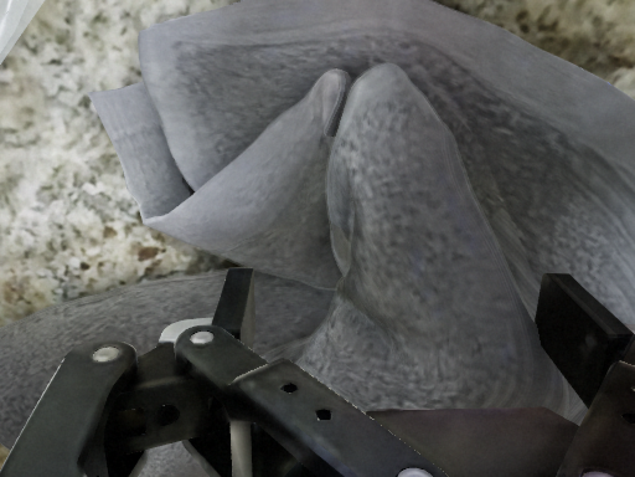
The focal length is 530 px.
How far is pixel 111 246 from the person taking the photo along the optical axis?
0.23m

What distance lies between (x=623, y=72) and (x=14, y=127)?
23.9 cm

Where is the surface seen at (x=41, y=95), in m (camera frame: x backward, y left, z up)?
(-0.205, 0.106, 0.055)

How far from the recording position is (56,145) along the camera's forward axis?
21.2 cm

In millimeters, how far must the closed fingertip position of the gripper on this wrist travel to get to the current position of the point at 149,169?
103

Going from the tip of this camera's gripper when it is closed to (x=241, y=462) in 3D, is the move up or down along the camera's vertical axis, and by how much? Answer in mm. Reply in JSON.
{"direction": "down", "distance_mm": 27}

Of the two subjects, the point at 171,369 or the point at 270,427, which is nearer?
the point at 270,427

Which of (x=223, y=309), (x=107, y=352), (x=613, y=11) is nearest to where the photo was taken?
(x=107, y=352)

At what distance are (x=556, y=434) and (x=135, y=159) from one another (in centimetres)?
17.1

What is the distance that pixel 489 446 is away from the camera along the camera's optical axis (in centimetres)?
8.7

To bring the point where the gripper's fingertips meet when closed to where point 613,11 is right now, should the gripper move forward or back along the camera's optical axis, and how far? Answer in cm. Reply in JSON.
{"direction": "forward", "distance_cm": 2.7}

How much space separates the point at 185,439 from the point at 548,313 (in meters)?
0.10

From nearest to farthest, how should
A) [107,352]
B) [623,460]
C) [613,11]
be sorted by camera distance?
[623,460] < [107,352] < [613,11]

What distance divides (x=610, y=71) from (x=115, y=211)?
8.10 inches

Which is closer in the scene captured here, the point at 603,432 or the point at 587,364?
the point at 603,432

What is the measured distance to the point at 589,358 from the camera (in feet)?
0.43

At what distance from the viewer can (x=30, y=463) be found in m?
0.08

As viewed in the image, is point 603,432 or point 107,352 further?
point 107,352

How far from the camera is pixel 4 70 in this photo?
20.2 cm

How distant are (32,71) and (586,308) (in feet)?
0.67

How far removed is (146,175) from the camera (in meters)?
0.21

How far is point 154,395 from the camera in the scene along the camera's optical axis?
10.6 cm

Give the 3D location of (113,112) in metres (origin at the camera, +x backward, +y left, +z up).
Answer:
(-0.201, 0.077, 0.047)

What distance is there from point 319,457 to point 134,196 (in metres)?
0.15

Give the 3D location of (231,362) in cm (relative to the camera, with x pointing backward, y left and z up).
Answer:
(-10.3, 1.7, -2.4)

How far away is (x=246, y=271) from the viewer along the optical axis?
15.1 centimetres

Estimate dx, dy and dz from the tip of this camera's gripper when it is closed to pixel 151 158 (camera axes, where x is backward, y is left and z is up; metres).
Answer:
(-0.033, 0.087, 0.045)
